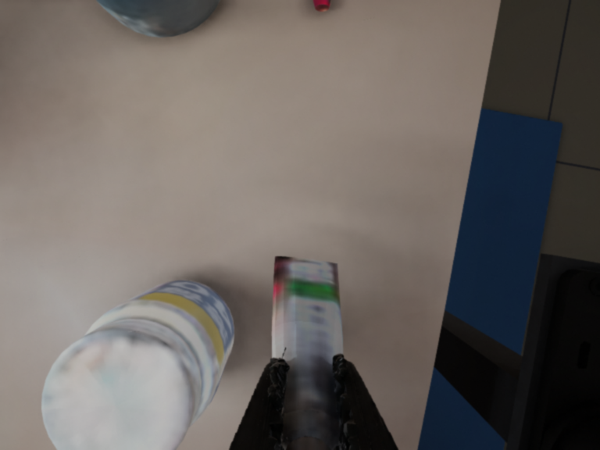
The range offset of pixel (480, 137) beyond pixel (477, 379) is 638mm.
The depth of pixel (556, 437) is 229mm.
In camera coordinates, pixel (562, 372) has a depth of 237mm.
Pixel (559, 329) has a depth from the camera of 238mm.
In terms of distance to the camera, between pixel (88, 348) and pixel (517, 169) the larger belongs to pixel (517, 169).
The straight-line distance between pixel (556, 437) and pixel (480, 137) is 859mm.
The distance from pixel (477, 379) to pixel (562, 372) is 121mm.
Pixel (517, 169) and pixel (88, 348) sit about 1017mm from each other.
